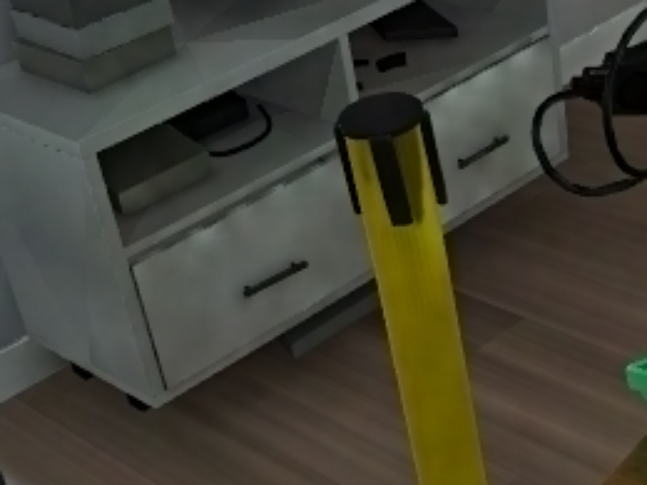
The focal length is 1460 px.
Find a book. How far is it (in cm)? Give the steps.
Pixel: (113, 36)
Endpoints: (20, 36), (171, 23)
Apparent size = sqrt((171 - 20)**2 + (36 - 23)**2) = 152 px
Actual size ~ 25.2 cm
Distance from the camera = focal length * actual size / apparent size = 1460 * 25.2 / 152 = 242.1 cm
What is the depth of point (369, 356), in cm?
265.5
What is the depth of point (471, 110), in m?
2.729
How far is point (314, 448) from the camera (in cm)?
244.5
